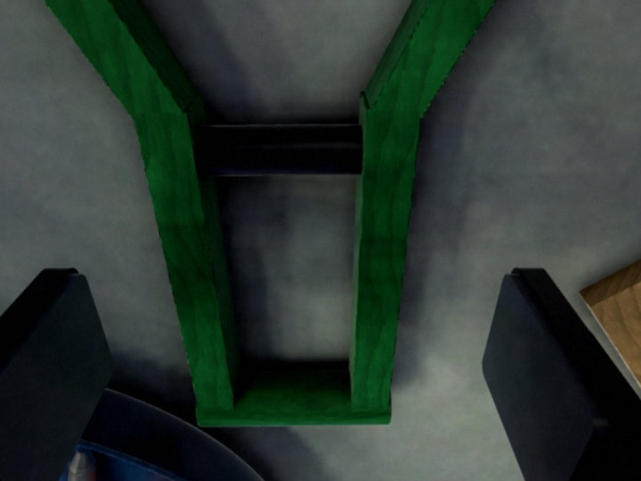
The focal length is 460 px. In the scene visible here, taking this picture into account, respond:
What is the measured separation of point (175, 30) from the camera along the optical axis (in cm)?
10.4

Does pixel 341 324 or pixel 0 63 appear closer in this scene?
pixel 0 63

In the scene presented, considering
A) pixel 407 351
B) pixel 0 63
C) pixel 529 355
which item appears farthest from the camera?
pixel 407 351

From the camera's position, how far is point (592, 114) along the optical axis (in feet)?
0.379

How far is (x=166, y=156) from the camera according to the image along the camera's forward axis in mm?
103

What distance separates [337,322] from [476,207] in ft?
0.190

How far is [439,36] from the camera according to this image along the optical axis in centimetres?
9.0

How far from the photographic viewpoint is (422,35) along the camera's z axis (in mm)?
90

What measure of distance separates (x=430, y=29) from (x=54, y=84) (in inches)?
3.48

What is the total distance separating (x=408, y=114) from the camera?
0.322 ft

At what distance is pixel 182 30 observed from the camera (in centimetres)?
10.4

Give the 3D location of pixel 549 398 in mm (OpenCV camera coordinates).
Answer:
(39, 27, 78)

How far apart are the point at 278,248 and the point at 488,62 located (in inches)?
2.94

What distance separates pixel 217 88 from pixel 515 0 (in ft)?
0.233

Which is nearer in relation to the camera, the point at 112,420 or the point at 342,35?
the point at 342,35

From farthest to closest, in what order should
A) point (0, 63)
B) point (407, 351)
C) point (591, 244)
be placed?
point (407, 351) > point (591, 244) > point (0, 63)

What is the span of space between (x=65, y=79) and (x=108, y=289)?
64 millimetres

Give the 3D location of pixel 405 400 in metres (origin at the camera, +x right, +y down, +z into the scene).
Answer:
(0.032, 0.061, 0.174)

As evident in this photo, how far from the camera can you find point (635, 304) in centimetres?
13.8

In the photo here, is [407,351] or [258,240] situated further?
[407,351]

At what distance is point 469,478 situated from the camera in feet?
0.666

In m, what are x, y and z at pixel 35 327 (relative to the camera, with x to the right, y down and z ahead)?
(-0.050, 0.015, 0.081)

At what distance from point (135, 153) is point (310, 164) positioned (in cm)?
4.9
